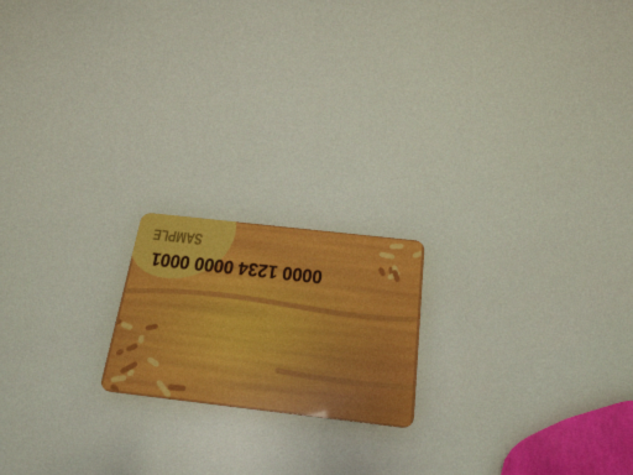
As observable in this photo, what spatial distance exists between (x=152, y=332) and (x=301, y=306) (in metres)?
0.043

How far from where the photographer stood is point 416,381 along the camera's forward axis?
6.87 inches

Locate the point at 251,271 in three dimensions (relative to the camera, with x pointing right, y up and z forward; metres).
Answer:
(-0.019, -0.010, 0.188)

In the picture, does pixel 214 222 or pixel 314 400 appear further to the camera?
pixel 214 222

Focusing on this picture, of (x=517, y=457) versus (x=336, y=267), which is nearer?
(x=517, y=457)

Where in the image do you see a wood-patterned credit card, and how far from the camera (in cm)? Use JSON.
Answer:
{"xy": [214, 313], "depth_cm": 18.3}

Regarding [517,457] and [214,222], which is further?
[214,222]

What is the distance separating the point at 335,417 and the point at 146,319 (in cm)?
6.1

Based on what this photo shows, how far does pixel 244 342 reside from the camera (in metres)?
0.180

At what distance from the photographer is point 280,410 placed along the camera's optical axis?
0.173m

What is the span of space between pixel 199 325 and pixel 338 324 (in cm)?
4.0

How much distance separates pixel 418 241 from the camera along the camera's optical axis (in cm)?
19.0

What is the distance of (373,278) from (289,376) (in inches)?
1.47

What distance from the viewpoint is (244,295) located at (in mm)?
185

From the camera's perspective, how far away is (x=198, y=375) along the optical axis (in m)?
0.176

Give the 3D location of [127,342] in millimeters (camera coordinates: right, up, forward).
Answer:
(-54, -30, 180)

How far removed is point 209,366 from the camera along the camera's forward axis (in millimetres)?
177

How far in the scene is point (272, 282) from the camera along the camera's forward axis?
0.186 metres
